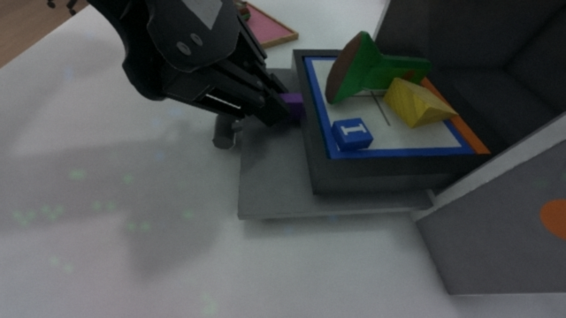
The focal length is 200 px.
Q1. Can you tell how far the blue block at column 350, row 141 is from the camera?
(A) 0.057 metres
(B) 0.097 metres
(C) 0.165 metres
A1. B

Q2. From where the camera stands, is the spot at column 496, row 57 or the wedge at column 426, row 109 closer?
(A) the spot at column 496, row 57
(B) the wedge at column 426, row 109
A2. B

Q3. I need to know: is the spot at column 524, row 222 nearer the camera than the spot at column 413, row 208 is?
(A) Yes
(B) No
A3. A

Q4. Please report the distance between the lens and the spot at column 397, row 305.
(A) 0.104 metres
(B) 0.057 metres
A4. A

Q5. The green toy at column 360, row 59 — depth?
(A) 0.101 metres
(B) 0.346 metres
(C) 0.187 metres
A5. A

